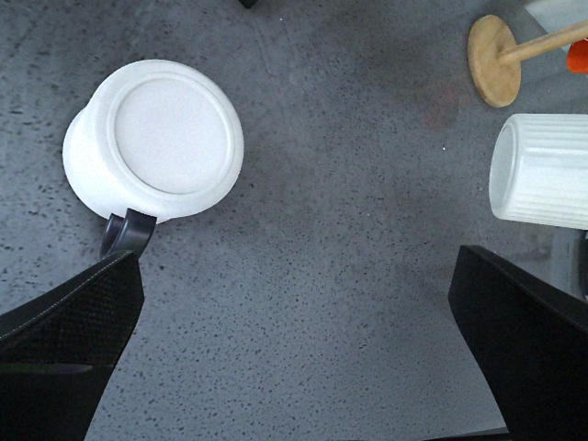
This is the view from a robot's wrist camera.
Measured from the camera, the white cup located at (154, 152) is 20.7 cm away.
Of the wooden cup tree located at (489, 50) and pixel (476, 341), the one farther from the camera is the wooden cup tree located at (489, 50).
Relative to the camera, pixel (35, 36) sits at a depth of 24.8 cm.
The camera depth at pixel (173, 157) is 21.3 cm.
The camera is separated from pixel (549, 297) by 8.4 cm.
